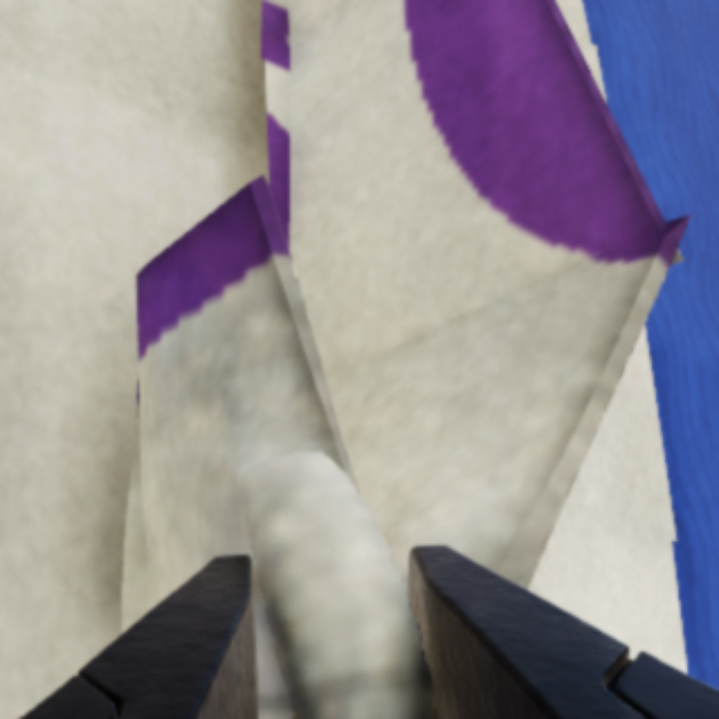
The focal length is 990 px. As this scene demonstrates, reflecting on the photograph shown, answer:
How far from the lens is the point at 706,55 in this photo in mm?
426

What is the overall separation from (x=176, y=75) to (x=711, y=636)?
0.683 ft

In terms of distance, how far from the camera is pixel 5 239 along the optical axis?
0.190 meters

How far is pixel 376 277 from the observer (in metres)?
0.183

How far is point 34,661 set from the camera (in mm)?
160

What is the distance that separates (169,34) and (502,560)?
167 millimetres

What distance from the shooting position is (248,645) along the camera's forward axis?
0.088 meters

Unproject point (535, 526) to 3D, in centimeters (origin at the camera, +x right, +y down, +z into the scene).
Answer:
(2.2, 2.1, 12.5)

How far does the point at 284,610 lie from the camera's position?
90mm

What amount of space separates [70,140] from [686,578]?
20.3 centimetres

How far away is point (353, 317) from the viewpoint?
0.594 ft

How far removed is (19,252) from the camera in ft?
0.625

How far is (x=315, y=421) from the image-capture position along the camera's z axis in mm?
119

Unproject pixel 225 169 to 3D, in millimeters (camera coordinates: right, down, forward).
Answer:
(-31, -43, 232)

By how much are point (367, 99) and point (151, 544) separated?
103 mm

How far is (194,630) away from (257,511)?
0.82 inches

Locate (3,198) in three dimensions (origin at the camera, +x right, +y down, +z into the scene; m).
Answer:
(-0.069, -0.031, 0.193)
